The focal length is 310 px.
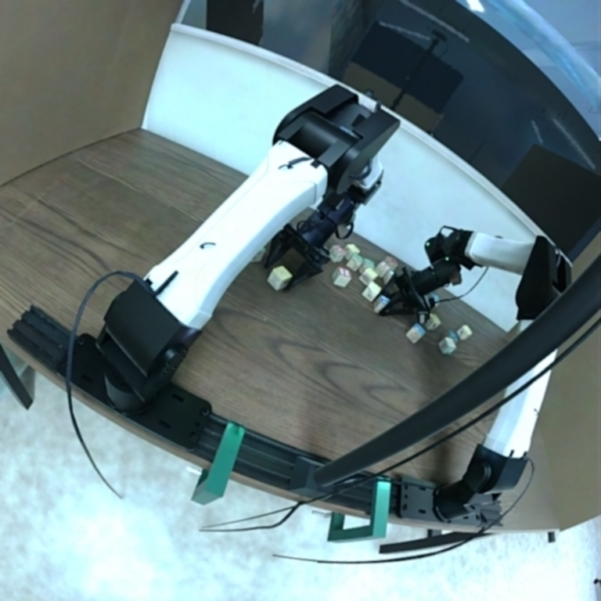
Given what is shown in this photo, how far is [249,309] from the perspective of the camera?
54.7 cm

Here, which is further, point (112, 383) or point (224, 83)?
point (224, 83)

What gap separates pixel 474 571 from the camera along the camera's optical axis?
988 mm

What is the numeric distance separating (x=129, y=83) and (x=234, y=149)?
400 millimetres

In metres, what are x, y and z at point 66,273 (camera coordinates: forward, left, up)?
(0.406, 0.381, 0.044)

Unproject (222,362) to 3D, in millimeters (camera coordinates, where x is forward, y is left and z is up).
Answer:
(449, 117, -93)

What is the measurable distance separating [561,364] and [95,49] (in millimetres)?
1609

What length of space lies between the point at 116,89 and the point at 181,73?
212 millimetres

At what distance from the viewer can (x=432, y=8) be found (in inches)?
20.43

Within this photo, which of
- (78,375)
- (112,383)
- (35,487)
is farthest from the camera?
(35,487)

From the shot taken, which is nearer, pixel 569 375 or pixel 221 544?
pixel 569 375

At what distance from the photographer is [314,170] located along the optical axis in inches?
10.91

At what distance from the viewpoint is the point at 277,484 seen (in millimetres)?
343

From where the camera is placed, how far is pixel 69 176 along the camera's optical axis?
0.548 m

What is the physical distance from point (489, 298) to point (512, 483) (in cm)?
84.9

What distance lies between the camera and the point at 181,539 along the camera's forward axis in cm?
74.5

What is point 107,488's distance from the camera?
29.22 inches
